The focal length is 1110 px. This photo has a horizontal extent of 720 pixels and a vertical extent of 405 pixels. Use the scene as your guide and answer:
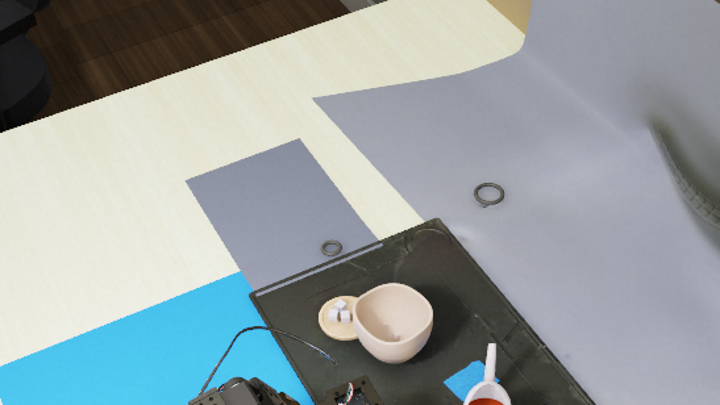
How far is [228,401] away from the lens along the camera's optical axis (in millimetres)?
959

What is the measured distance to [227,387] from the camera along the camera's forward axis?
0.973 metres

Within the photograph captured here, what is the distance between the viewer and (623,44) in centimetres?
138.0

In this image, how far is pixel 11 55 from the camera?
2064 millimetres

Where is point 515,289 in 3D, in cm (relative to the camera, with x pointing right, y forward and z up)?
(17.6, 128.6, -10.0)

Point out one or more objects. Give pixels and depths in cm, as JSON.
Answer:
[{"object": "grey sheet", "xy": [261, 190], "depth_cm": 141.3}, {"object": "beige rounded container", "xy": [392, 316], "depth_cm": 122.5}]

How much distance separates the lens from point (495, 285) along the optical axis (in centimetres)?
128.5

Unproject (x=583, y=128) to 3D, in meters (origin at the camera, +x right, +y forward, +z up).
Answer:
(0.287, 1.460, 0.096)

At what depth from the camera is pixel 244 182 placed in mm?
1424

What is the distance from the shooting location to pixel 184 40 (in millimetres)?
2893

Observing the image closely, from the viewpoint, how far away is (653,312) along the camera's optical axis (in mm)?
1259

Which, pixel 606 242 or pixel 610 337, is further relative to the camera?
pixel 606 242

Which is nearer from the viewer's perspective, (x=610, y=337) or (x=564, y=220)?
(x=610, y=337)

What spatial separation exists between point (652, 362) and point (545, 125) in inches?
15.28

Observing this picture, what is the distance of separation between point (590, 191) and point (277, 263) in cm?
39.9

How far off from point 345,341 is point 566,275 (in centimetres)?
27.1

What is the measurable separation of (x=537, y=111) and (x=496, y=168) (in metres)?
0.119
